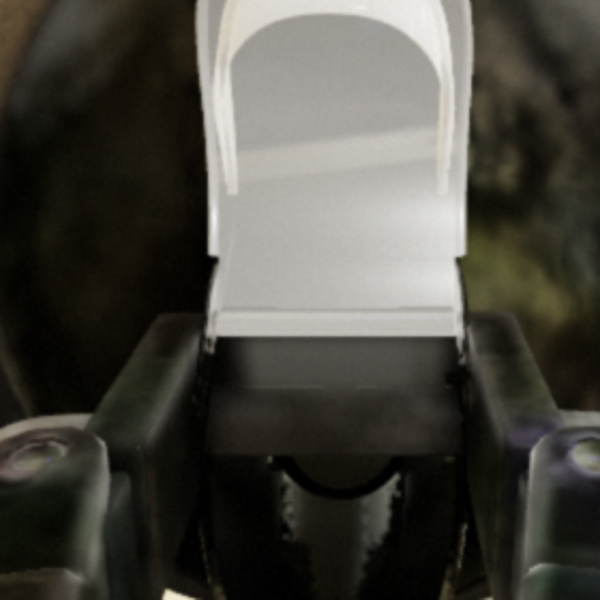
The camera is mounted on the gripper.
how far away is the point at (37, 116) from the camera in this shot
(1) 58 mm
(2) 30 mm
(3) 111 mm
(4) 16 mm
3

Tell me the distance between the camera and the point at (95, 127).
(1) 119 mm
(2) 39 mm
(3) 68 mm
1

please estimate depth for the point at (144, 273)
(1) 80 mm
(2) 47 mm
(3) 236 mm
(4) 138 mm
4

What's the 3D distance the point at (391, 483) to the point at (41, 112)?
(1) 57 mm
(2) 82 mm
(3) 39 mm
2

